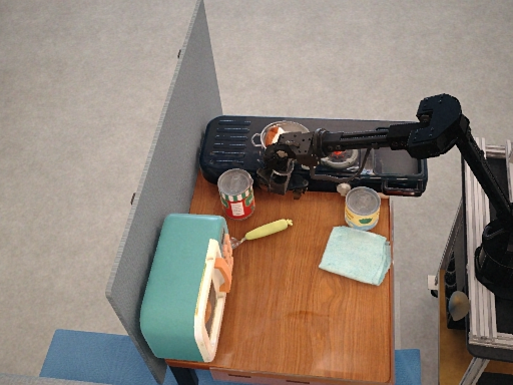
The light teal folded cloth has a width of twelve centimetres.
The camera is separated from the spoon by one hundred seventeen centimetres.
